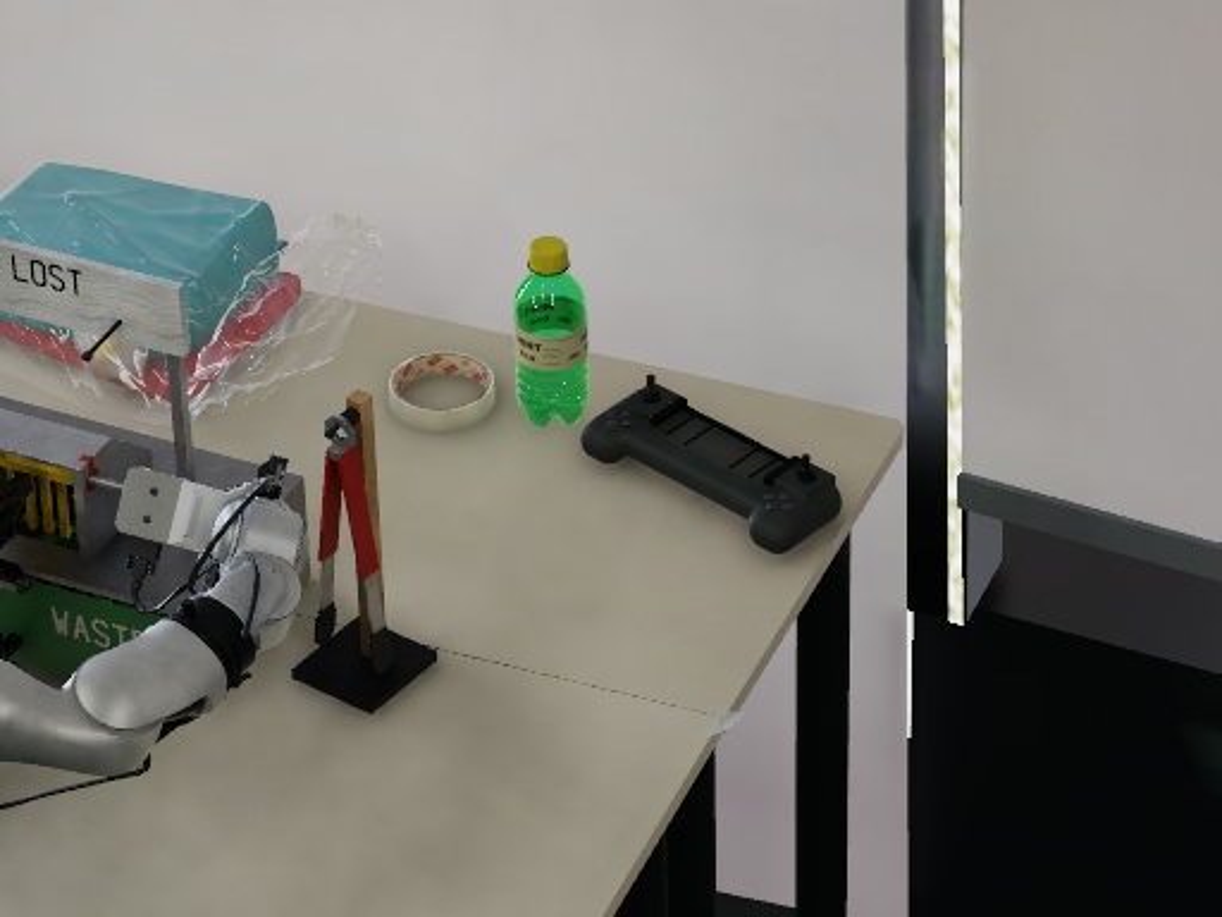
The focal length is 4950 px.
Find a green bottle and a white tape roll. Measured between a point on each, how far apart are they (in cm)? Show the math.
Green bottle: at (564, 316), depth: about 388.0 cm
White tape roll: at (454, 366), depth: about 401.0 cm
Difference across the image: about 9.7 cm
Depth difference = 401.0 - 388.0 = 13.0 cm
Distance = sqrt(difference across the image^2 + depth difference^2) = sqrt(9.7^2 + 13.0^2) = 16.2 cm
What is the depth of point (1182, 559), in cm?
419.2
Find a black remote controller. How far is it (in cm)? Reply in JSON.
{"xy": [757, 490], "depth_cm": 382.3}
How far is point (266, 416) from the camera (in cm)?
397.2
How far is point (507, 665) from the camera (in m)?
3.71
